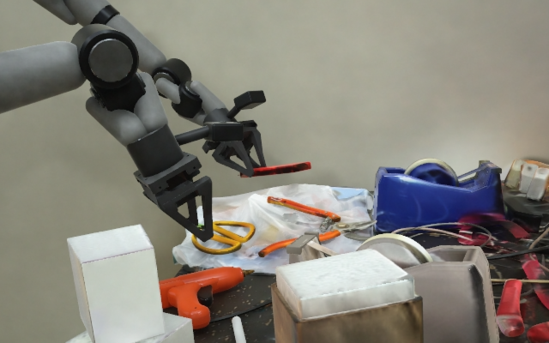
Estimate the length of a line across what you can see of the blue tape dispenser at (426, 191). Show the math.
Real span ≈ 20.3 cm
Edges: (373, 197), (501, 185)
Span in the image = √((501 − 373)² + (197 − 185)²) = 129 px
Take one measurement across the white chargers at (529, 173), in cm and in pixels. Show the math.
Real span ≈ 5.4 cm
Edges: (522, 192), (534, 163)
Span in the image = √((534 − 522)² + (192 − 163)²) = 31 px
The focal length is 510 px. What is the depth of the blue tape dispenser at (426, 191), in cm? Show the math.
Depth = focal length × real span ÷ span in the image = 510 × 20.3 ÷ 129 = 80.3 cm
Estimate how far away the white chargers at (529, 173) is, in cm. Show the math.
Depth = focal length × real span ÷ span in the image = 510 × 5.4 ÷ 31 = 88.8 cm
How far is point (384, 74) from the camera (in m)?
1.084
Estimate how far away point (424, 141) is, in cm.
110.2
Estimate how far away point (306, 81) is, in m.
1.112
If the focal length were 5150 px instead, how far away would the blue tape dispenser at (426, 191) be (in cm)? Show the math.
Depth = focal length × real span ÷ span in the image = 5150 × 20.3 ÷ 129 = 810.4 cm
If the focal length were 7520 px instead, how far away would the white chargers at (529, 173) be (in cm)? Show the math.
Depth = focal length × real span ÷ span in the image = 7520 × 5.4 ÷ 31 = 1309.9 cm
